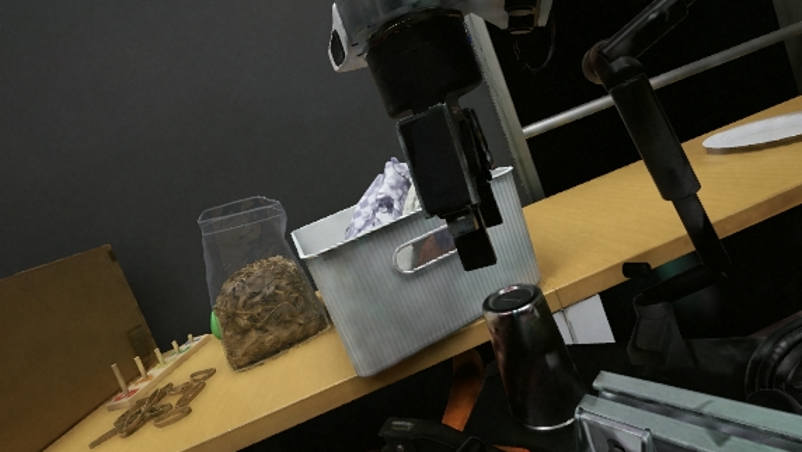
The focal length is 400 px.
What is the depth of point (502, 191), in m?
0.51
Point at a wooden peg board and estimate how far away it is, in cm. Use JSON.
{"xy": [129, 393], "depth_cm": 66.1}
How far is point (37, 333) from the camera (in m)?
0.63
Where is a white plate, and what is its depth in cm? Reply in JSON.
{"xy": [788, 131], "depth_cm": 78.5}
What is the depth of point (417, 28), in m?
0.25
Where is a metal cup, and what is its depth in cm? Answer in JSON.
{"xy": [533, 372], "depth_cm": 28.8}
